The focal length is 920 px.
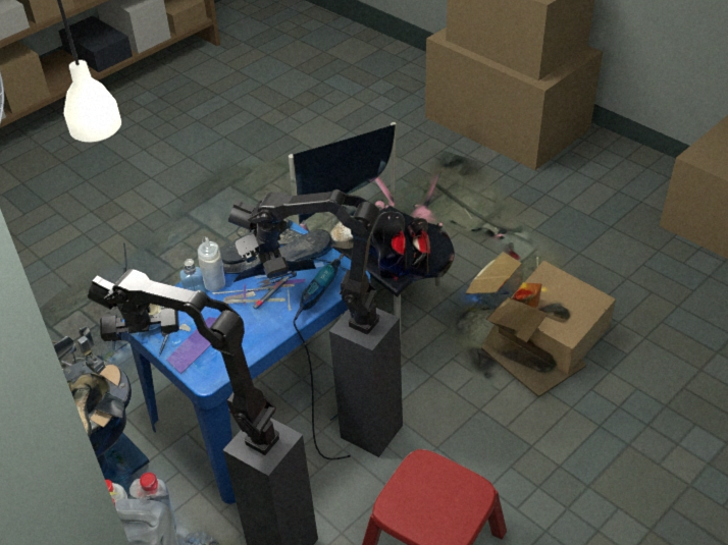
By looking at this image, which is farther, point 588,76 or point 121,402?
point 588,76

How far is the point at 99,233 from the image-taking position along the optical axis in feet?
11.88

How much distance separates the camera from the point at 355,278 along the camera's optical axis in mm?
2390

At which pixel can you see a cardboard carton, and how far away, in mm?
(573, 312), 3005 mm

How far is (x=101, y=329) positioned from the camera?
2.18 metres

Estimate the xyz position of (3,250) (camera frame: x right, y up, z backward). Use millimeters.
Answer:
(-419, 26, -1050)

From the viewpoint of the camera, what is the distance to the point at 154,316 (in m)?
2.21

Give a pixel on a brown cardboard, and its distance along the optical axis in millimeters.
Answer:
(533,368), 2997 millimeters

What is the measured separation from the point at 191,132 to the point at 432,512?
7.666 feet

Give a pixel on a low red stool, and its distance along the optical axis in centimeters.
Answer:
[418,504], 239.5 centimeters

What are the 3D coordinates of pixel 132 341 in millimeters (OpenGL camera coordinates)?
(-653, -195, -2566)

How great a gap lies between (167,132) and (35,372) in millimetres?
3099

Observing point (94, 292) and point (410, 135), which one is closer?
point (94, 292)

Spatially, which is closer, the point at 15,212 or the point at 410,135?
the point at 15,212

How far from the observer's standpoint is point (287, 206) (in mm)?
2290

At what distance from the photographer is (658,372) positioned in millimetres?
2984

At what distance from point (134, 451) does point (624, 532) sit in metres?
1.44

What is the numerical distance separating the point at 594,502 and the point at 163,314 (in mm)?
1338

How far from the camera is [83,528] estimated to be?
1.34m

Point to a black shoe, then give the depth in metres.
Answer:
(392,263), 2.878 metres

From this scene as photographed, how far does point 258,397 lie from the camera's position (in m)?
2.16
